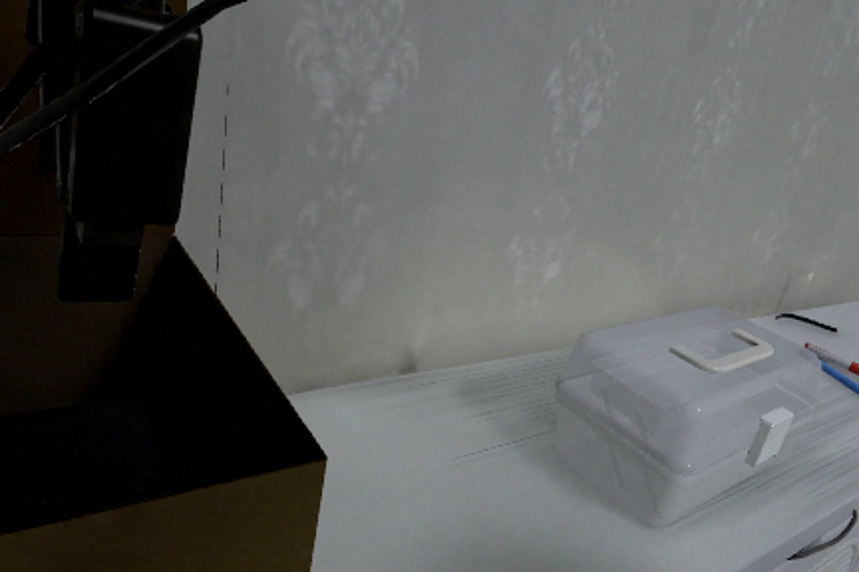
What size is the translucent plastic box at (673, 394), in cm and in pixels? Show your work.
Physical size ≈ 19.2 cm
Opposite edges: (594, 329), (763, 467)
Size in the image = √((763 − 594)² + (467 − 329)²) = 218 px
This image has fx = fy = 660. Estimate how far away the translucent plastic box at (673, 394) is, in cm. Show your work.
Distance from the camera = focal length × physical size / size in the image = 660 × 19.2 / 218 = 58.1 cm
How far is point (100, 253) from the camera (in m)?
0.216
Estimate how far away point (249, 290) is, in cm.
54.9
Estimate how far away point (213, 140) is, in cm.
48.5
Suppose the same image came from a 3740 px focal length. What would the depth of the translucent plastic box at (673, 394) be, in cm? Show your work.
Distance from the camera = focal length × physical size / size in the image = 3740 × 19.2 / 218 = 329.4 cm
